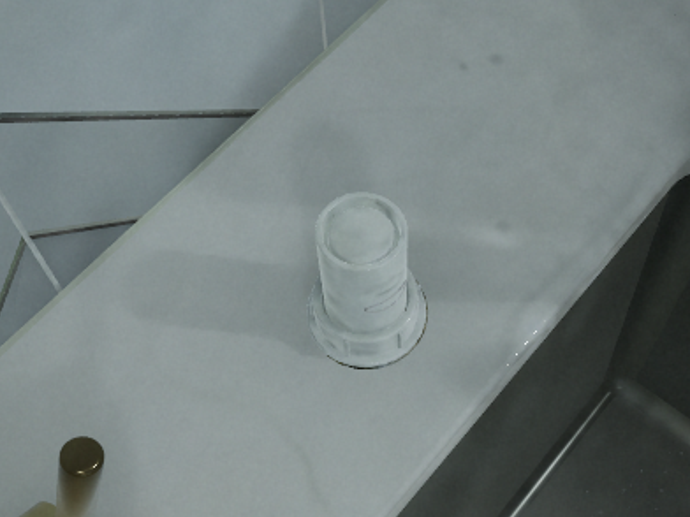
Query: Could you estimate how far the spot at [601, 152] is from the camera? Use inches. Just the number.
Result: 16.7
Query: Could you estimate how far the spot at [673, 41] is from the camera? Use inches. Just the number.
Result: 17.7
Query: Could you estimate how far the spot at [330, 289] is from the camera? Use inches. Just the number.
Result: 14.0
